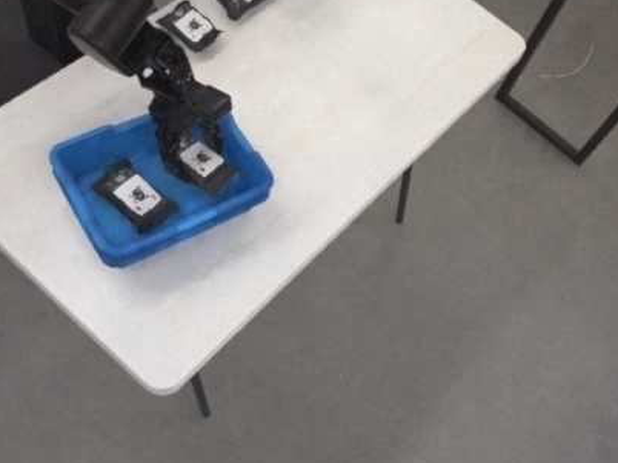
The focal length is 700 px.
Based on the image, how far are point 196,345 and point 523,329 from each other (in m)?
1.300

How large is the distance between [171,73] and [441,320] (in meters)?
1.324

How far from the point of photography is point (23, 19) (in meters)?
2.061

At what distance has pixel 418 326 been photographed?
2.113 m

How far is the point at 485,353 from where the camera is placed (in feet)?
6.904

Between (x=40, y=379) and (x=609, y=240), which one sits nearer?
(x=40, y=379)

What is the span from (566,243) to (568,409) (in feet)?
1.905

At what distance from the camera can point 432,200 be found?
2346 millimetres

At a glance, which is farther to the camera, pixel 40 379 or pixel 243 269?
pixel 40 379

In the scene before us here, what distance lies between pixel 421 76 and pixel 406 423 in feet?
3.183

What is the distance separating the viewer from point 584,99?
105.97 inches

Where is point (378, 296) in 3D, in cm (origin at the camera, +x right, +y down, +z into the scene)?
(21.5, 19.8, 214.2)

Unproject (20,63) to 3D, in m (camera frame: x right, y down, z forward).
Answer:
(-0.793, -0.461, 1.984)

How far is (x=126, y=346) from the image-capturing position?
1.177m

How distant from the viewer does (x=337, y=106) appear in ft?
4.918

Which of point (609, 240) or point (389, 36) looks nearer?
point (389, 36)

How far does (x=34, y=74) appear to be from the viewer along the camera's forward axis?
1.974m

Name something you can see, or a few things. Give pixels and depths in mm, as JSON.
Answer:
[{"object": "black packet", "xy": [191, 151], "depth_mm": 1266}]
